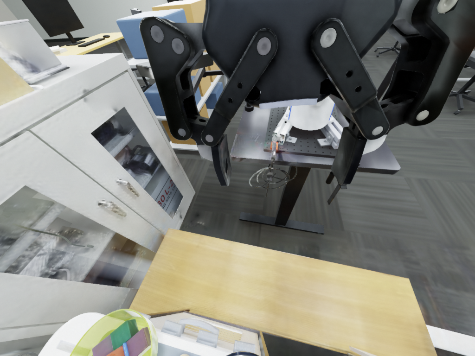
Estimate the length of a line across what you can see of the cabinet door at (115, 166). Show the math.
True size ≈ 62.2 cm
Edge pixels: (76, 99), (147, 222)
Apparent size = √((147 - 76)² + (222 - 99)²) = 142 px
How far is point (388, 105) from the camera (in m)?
0.090
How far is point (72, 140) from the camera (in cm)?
51.5
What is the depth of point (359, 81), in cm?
7.2
